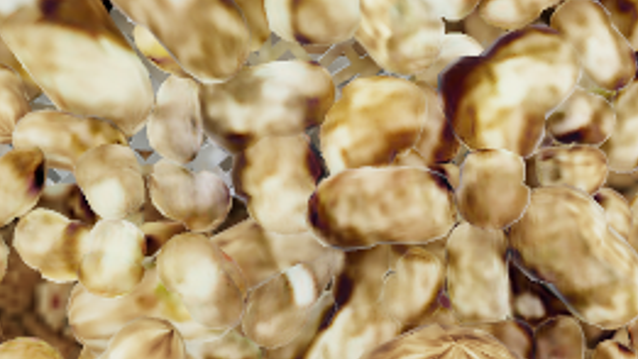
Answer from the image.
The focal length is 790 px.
Which is at less depth: the spot at pixel [521, 191] or the spot at pixel [201, 228]? the spot at pixel [521, 191]
Looking at this photo, is the spot at pixel [130, 54] farther from the camera than the spot at pixel [473, 333]? yes
Less than 10 cm between the lens and the spot at pixel [52, 64]? no
